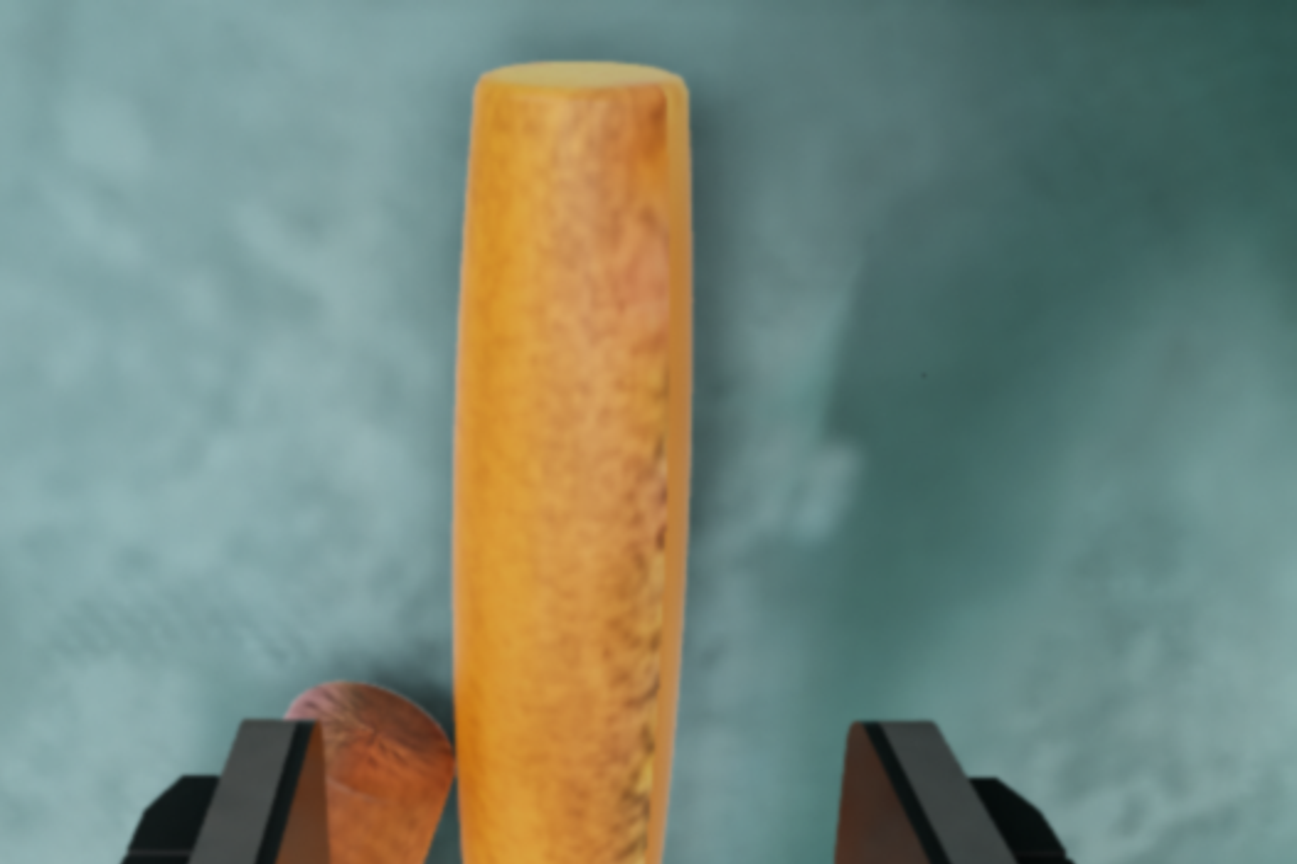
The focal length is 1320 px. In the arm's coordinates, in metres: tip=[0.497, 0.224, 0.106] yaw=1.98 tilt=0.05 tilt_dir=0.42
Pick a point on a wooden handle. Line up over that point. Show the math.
Wooden handle: pixel (614, 198)
Going straight down, the gripper lands at: (568, 622)
Gap right in the picture ≈ 0.004 m
Gap up in the picture ≈ 0.049 m
Picture right, in the arm's axes = (cos(yaw), sin(yaw)) = (cos(1.98), sin(1.98)) = (-0.398, 0.917)
Picture up, in the arm's axes = (-sin(yaw), cos(yaw)) = (-0.917, -0.398)
Move = gap right × picture right + gap up × picture up = 0.004 × (-0.398, 0.917) + 0.049 × (-0.917, -0.398) = (-0.047, -0.016) m
Target = tip + move = (0.497, 0.224) + (-0.047, -0.016) = (0.450, 0.208) m
Length of the move = √((-0.047)² + (-0.016)²) = 0.050 m
Lined up to begin with (within 0.02 m)? 0.050 ≥ 0.02, so no
